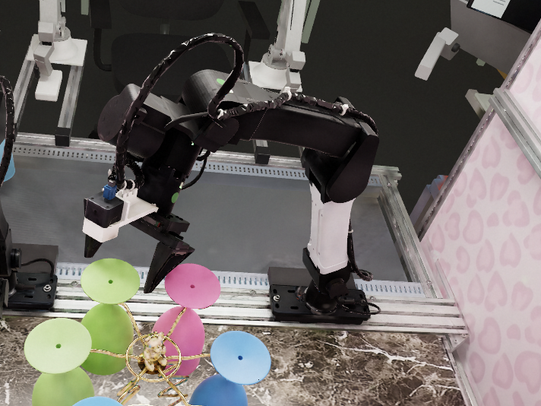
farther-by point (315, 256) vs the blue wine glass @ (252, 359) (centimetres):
32.6
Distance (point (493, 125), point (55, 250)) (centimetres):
90.9
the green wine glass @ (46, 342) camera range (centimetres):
64.8
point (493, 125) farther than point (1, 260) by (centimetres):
31.0
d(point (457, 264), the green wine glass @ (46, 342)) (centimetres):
92.2
